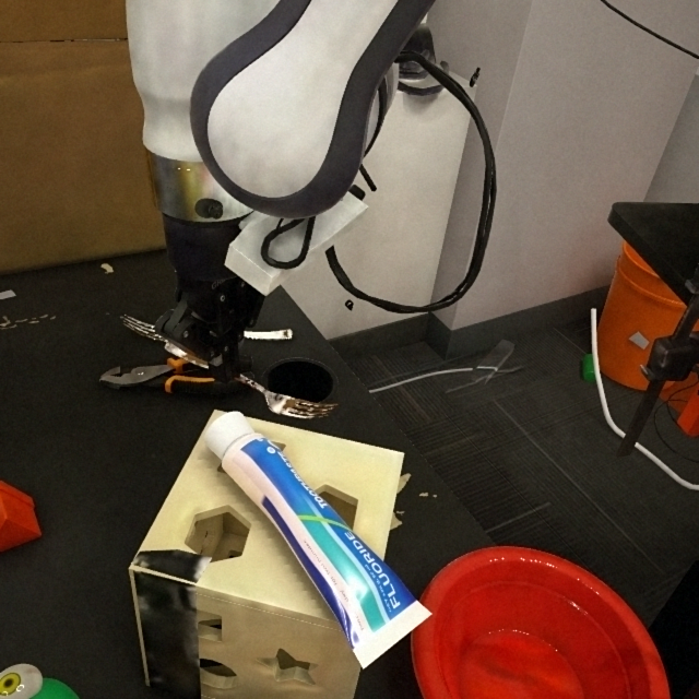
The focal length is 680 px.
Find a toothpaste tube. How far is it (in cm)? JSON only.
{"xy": [374, 612], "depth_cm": 36.8}
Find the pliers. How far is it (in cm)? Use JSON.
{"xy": [150, 379], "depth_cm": 69.7}
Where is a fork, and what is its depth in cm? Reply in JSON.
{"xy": [285, 406], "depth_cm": 61.7}
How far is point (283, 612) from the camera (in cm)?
37.9
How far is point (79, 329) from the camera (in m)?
0.767
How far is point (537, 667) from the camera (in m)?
0.510
